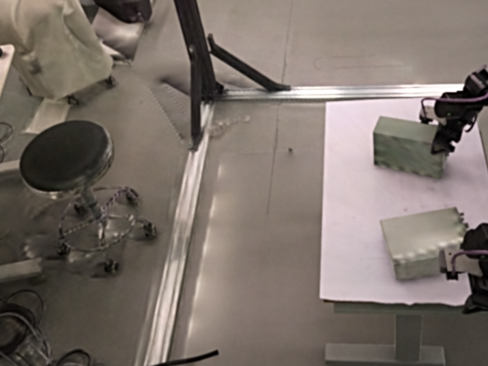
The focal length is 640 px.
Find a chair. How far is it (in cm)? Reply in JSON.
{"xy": [59, 49], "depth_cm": 316.4}
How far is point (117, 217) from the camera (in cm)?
264.1
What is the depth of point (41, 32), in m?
3.04
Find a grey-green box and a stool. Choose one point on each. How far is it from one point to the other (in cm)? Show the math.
Grey-green box: pixel (417, 239), depth ≈ 172.2 cm
Stool: pixel (50, 160), depth ≈ 233.9 cm
Difference across the image ≈ 119.6 cm
Depth difference = 233.9 - 172.2 = 61.7 cm
Straight-line distance = √(difference across the image² + depth difference²) = √(119.6² + 61.7²) = 134.6 cm
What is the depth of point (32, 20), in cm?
298.9
